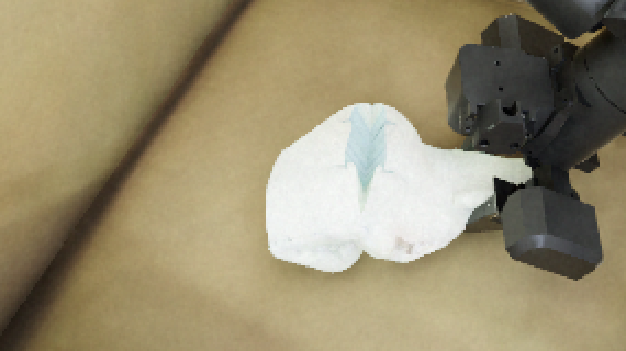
Seen from the camera, the white cloth at pixel [403, 211] lies at a depth of 61 cm.
The segment joining the spot at [159, 248] and the white cloth at pixel [403, 211] has a length of 20 cm.
The picture puts the spot at [457, 106] at a depth of 56 cm.
distance from the spot at [427, 238] to the spot at [482, 137] is roughly 11 cm
